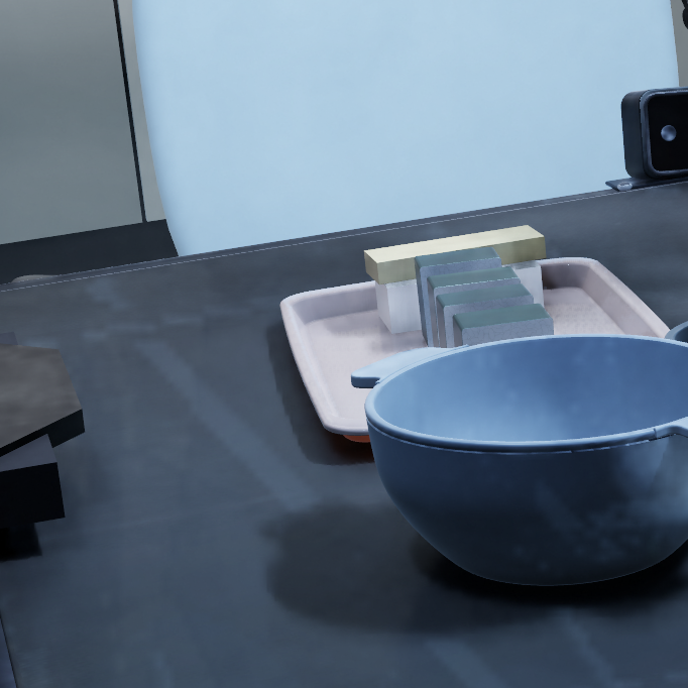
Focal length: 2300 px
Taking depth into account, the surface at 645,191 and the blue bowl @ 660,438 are 55.4 cm apart.
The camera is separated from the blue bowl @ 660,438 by 68.7 cm.
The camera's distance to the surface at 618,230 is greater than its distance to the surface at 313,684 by 48.5 cm.
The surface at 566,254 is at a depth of 111.6 cm.
